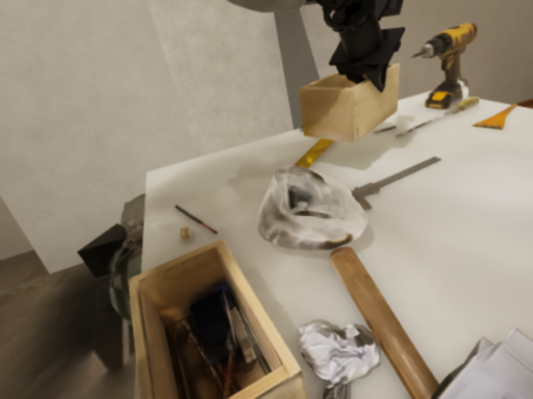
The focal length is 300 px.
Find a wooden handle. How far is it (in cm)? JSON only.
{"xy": [420, 381], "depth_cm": 25.0}
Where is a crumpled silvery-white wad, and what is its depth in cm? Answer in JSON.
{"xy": [338, 354], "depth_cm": 27.8}
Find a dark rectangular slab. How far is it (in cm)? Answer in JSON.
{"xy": [212, 325], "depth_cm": 32.2}
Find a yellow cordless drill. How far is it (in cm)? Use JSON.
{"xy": [448, 43], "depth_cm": 72.4}
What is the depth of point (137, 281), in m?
0.317
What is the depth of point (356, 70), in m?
0.491
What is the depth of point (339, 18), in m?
0.434
